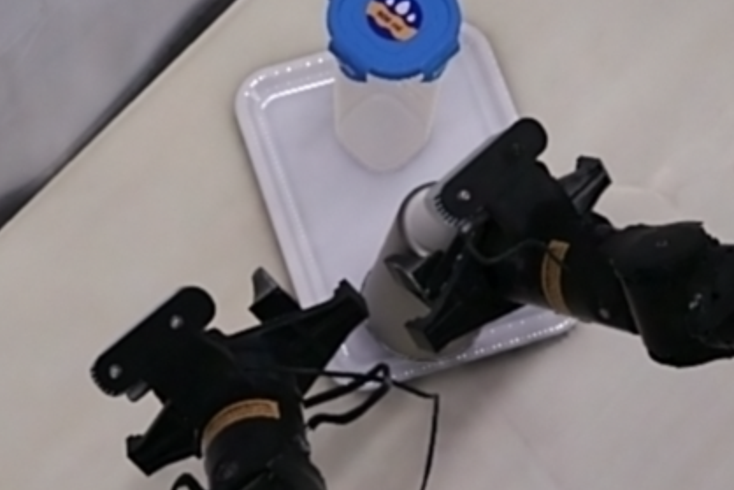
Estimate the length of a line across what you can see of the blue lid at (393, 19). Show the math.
Real size ≈ 8.7 cm
Opposite edges: (327, 19), (461, 19)
Apparent size = 461 - 327 = 134 px
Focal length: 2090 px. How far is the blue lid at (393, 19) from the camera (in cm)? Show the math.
Distance = focal length * real size / apparent size = 2090 * 8.7 / 134 = 135.7 cm
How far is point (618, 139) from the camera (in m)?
1.516
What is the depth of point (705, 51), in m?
1.544
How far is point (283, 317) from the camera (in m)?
1.183
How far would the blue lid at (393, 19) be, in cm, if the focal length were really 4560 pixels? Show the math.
Distance = focal length * real size / apparent size = 4560 * 8.7 / 134 = 296.1 cm
